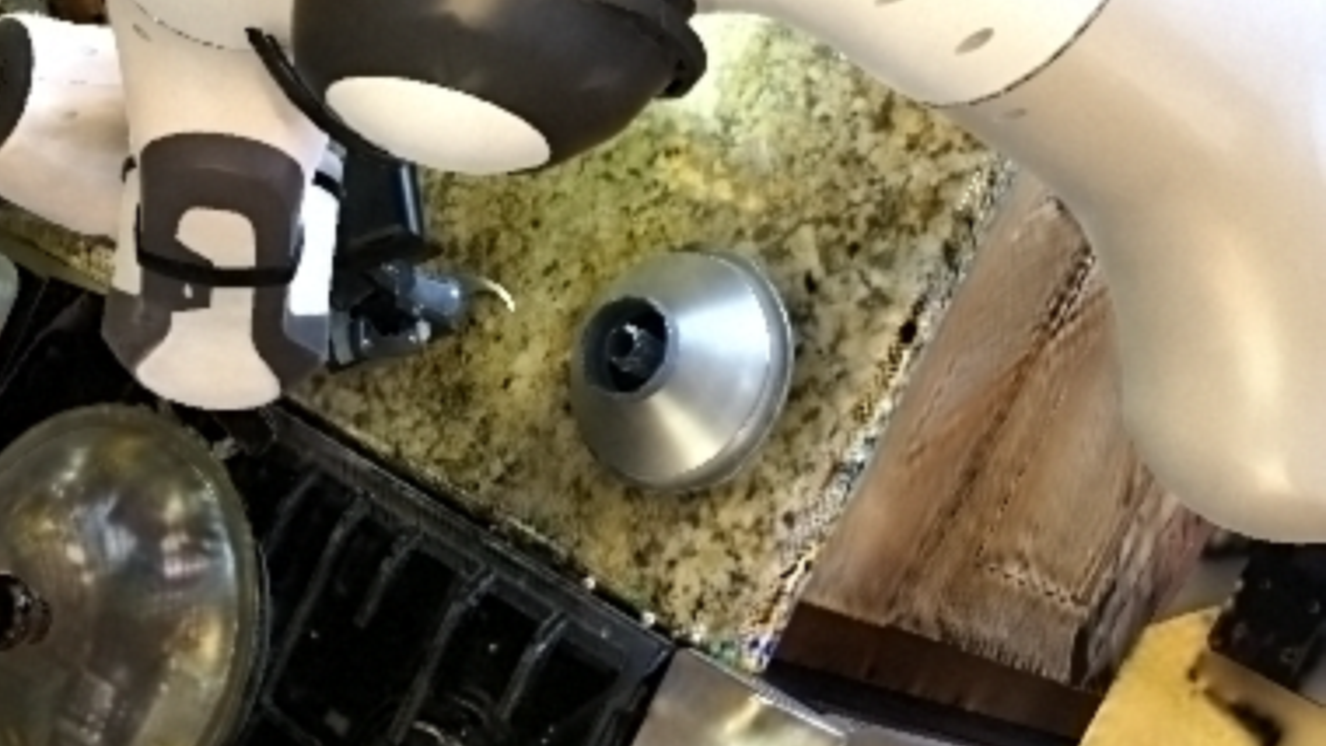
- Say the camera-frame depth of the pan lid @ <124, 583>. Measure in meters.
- about 1.4m
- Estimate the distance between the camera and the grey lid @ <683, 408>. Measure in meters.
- about 1.3m
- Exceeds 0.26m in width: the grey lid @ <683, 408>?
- no
